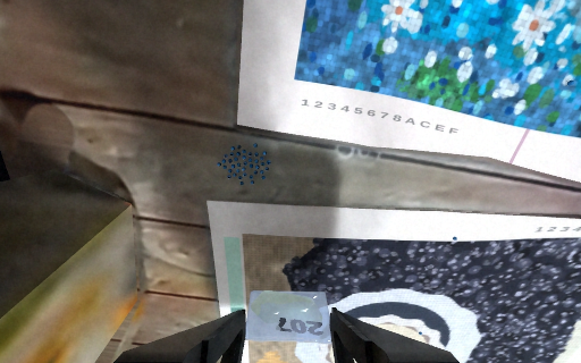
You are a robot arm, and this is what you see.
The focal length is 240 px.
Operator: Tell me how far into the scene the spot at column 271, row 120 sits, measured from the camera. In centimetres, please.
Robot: 13.3 cm
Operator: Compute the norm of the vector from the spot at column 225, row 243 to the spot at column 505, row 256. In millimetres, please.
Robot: 198 mm
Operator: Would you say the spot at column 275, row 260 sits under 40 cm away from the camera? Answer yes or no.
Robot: yes
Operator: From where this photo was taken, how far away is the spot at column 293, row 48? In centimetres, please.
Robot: 12.1 cm
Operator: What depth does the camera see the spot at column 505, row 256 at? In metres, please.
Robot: 0.172 m
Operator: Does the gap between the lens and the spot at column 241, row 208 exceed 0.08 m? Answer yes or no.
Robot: yes
